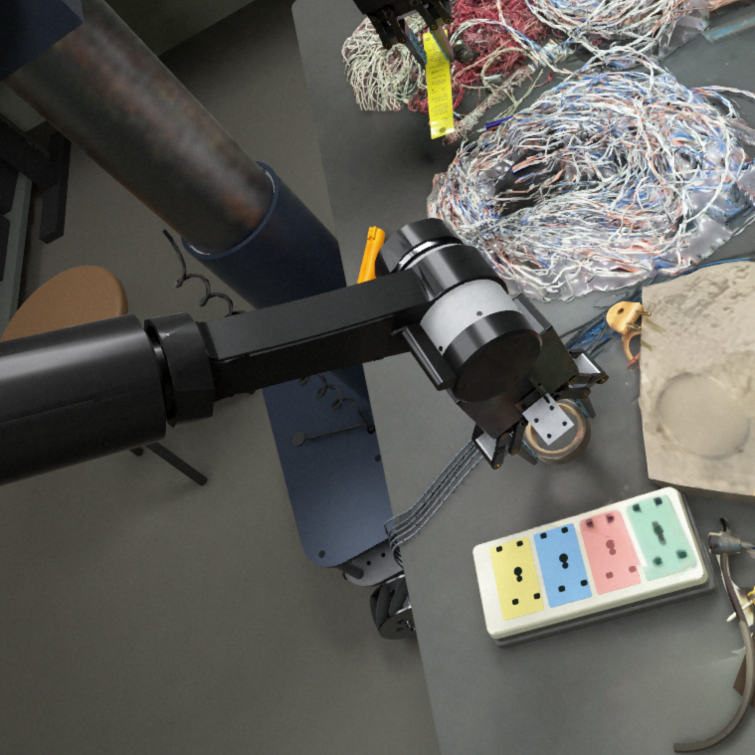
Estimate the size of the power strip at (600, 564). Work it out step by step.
Actual size: about 20.6 cm
Endpoints: (480, 596), (702, 537)
Apparent size = sqrt((702 - 480)^2 + (596 - 537)^2) = 230 px
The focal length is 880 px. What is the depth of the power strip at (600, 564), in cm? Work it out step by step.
Depth = focal length * actual size / apparent size = 880 * 20.6 / 230 = 78.8 cm
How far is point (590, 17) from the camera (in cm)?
110.6
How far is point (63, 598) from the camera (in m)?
2.08
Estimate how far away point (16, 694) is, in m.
2.00
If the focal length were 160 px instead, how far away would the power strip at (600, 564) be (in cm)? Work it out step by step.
Depth = focal length * actual size / apparent size = 160 * 20.6 / 230 = 14.3 cm
